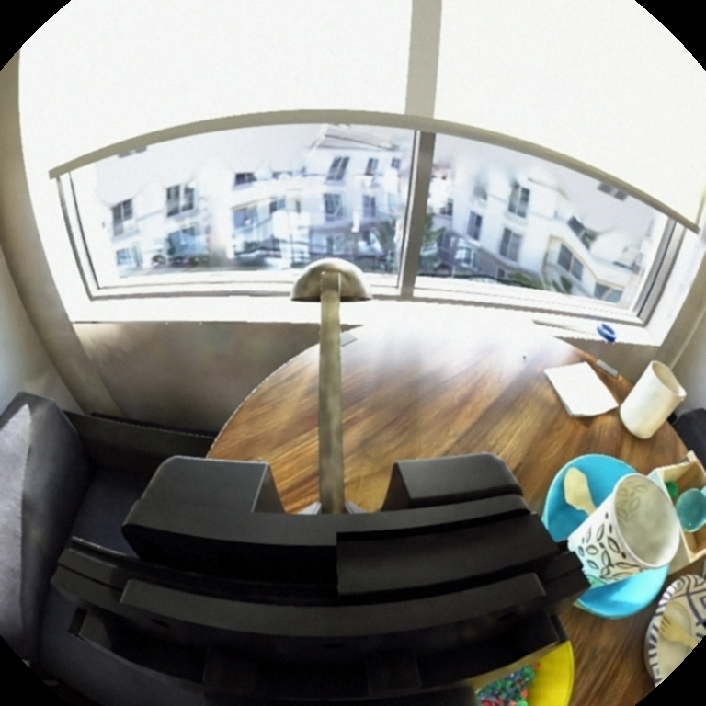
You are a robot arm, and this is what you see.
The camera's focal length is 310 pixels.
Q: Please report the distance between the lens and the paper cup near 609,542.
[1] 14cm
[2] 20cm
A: 1
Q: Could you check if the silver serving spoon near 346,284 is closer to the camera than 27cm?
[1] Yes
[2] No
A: 1
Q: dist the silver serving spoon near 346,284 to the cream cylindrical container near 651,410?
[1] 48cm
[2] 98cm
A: 1
